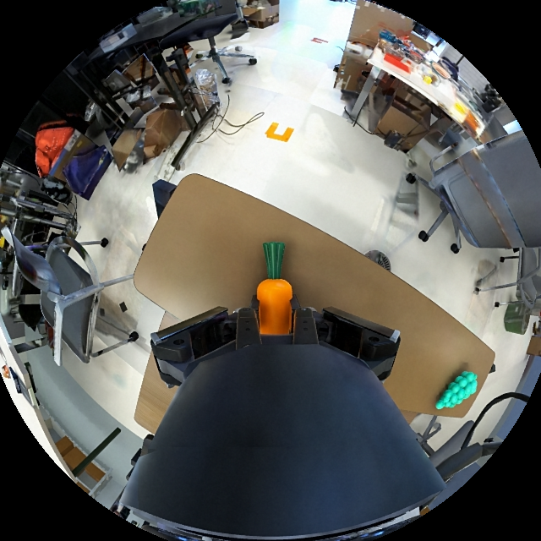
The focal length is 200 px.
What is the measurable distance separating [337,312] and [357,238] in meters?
1.02

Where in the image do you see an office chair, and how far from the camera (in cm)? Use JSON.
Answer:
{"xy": [477, 205], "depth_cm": 49.3}

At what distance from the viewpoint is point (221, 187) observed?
193 millimetres

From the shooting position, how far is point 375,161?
1.03 meters

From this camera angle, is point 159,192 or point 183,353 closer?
point 183,353

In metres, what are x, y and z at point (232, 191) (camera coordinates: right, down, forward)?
(-0.039, -0.082, 0.193)

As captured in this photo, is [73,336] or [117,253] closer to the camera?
[73,336]

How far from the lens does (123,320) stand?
102.1cm

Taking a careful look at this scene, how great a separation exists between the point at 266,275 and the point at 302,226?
0.06 m

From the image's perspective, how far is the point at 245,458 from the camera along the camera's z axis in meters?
0.02

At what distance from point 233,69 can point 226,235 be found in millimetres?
1912

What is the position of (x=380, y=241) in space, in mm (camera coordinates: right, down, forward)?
(636, -168, 1019)

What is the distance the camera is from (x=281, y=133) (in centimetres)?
103.8

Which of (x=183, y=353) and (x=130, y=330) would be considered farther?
(x=130, y=330)

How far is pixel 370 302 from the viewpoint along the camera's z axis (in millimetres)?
189

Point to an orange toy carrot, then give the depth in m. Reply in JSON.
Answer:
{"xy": [270, 306], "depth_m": 0.156}

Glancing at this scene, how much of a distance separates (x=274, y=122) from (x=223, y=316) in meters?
1.34

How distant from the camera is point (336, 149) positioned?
103.3cm

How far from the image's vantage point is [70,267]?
1.813ft

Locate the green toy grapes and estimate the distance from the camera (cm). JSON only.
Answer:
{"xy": [467, 379], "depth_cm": 15.6}
